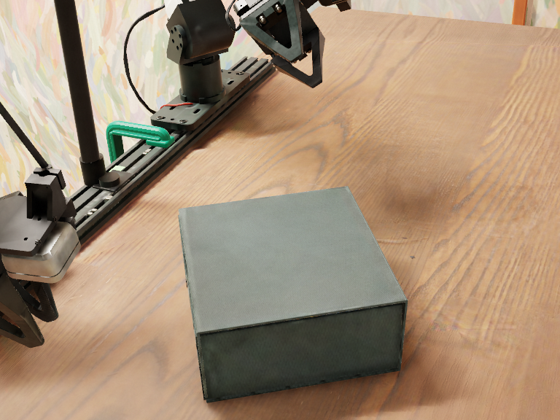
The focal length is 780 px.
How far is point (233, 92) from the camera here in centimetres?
119.7

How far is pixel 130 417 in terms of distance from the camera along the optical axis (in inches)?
26.94

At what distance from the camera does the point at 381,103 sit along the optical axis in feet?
3.98

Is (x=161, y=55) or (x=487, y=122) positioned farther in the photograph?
(x=161, y=55)

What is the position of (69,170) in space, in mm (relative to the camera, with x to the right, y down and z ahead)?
(-600, -111, 2226)

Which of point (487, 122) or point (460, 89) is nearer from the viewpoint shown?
point (487, 122)

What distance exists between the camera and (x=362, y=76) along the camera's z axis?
1.31m

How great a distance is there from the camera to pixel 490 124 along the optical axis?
44.72 inches

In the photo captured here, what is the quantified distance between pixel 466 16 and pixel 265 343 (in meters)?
1.06

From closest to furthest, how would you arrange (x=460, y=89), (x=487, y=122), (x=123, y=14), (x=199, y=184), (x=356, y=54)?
(x=199, y=184), (x=487, y=122), (x=460, y=89), (x=356, y=54), (x=123, y=14)

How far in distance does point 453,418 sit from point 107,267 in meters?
0.41

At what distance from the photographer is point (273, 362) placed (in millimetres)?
687

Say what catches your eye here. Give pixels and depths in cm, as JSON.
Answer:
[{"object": "dark green container", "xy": [232, 278], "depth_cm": 71.2}]

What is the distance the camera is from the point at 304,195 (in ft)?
2.72

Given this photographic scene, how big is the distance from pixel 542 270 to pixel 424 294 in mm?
134

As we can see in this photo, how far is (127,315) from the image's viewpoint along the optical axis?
0.80m

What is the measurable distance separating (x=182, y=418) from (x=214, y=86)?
59.3 centimetres

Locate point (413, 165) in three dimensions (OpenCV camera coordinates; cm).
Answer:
(17.8, -5.9, 104.2)
